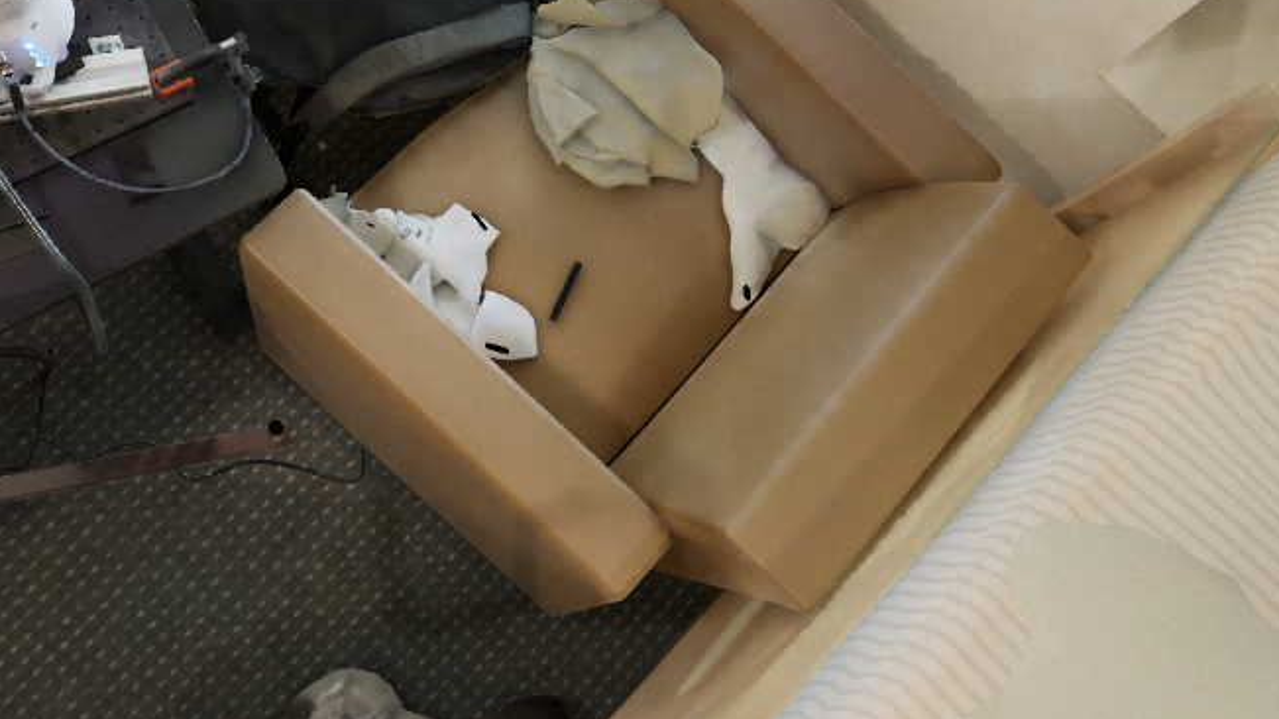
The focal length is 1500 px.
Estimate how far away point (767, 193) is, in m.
2.108
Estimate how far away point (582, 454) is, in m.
1.765
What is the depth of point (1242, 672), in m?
1.306
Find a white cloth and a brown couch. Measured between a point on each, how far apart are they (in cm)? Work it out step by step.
White cloth: at (761, 201), depth ≈ 210.2 cm
Brown couch: at (529, 458), depth ≈ 175.0 cm
Offset in the image plane ≈ 43.5 cm
Depth offset = 210.2 − 175.0 = 35.2 cm
Straight-line distance = √(offset in the image plane² + depth offset²) = √(43.5² + 35.2²) = 56.0 cm
